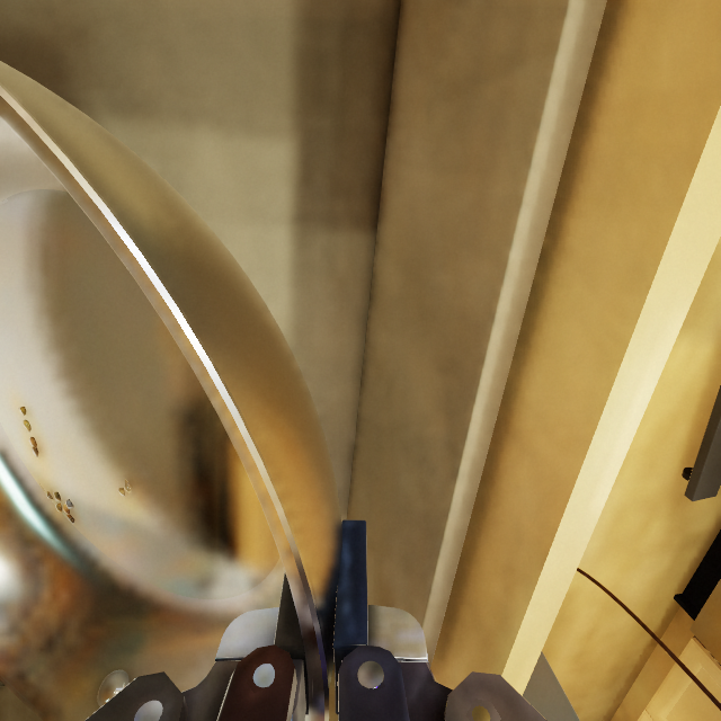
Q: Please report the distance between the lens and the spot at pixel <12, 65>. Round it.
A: 21 cm.
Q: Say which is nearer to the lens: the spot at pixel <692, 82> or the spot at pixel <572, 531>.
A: The spot at pixel <692, 82>.
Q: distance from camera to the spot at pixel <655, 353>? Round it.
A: 10 cm.
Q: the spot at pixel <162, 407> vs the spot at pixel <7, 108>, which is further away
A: The spot at pixel <162, 407>.
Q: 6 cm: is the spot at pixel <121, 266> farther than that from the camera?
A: Yep.
